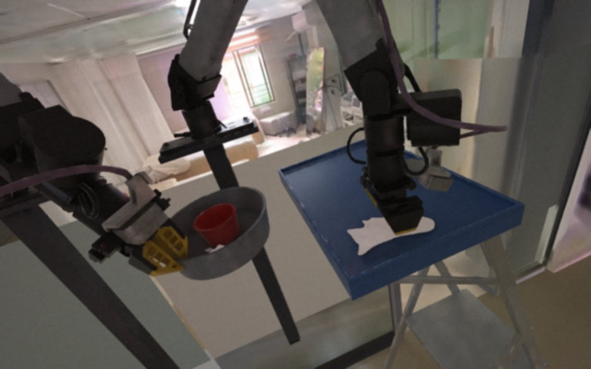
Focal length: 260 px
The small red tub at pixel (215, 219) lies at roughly 18.3 inches from the camera.
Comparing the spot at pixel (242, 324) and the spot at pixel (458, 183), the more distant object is the spot at pixel (242, 324).
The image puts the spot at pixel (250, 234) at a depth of 14.7 inches.
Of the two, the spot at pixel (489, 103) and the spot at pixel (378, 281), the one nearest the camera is the spot at pixel (378, 281).
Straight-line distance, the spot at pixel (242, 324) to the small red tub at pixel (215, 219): 46.2 inches.
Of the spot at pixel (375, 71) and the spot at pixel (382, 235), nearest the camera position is the spot at pixel (375, 71).
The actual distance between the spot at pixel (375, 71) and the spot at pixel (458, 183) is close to 14.7 inches.
